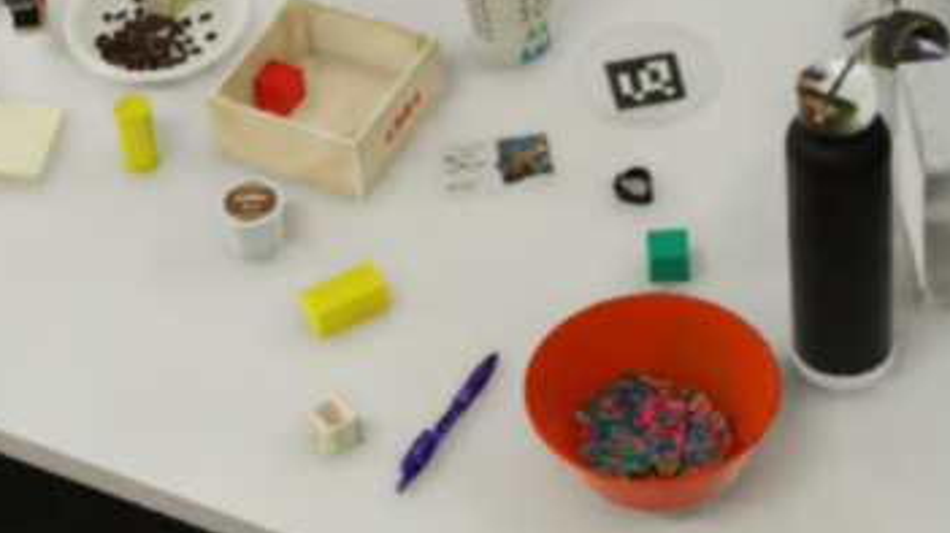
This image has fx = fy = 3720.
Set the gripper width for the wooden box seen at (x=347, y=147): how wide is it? 0.15 m
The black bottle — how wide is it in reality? 0.07 m
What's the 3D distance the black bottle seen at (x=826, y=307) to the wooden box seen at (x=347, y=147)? 0.40 m
